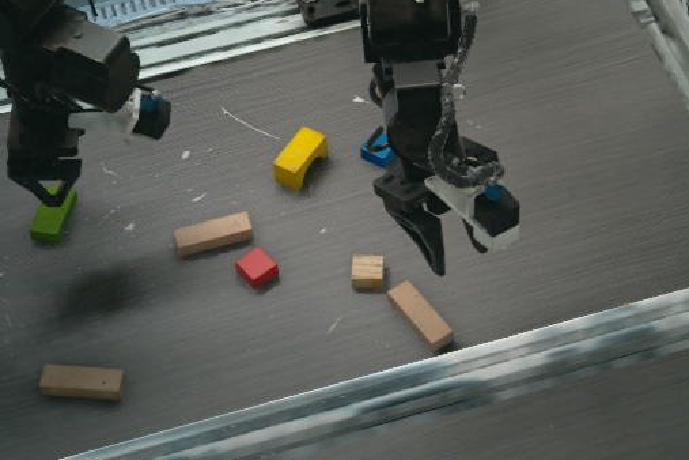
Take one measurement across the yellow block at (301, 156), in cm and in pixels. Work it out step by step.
Real span ≈ 6.5 cm
Opposite edges: (279, 183), (320, 133)
Span in the image = √((320 − 279)² + (183 − 133)²) = 65 px
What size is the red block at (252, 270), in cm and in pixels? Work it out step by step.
Real span ≈ 3.3 cm
Opposite edges: (242, 277), (270, 258)
Span in the image = √((270 − 242)² + (277 − 258)²) = 34 px
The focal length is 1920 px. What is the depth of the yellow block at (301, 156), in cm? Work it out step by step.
Depth = focal length × real span ÷ span in the image = 1920 × 6.5 ÷ 65 = 192.0 cm
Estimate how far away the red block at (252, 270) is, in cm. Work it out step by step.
Depth = focal length × real span ÷ span in the image = 1920 × 3.3 ÷ 34 = 186.4 cm
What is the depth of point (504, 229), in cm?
165.5
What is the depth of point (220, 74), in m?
2.051
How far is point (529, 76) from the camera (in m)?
2.039
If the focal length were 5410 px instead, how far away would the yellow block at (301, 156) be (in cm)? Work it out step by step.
Depth = focal length × real span ÷ span in the image = 5410 × 6.5 ÷ 65 = 541.0 cm
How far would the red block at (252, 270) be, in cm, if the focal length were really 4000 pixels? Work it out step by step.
Depth = focal length × real span ÷ span in the image = 4000 × 3.3 ÷ 34 = 388.2 cm
